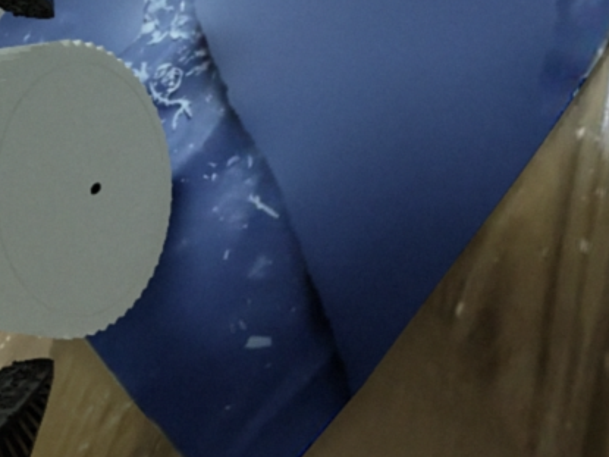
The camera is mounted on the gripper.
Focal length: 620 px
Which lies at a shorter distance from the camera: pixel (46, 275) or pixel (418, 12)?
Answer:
pixel (46, 275)
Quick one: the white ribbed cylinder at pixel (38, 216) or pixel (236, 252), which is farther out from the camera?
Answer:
pixel (236, 252)
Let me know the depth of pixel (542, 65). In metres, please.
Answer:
0.203
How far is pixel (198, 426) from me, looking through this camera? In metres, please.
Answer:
0.197
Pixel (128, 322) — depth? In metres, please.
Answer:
0.218
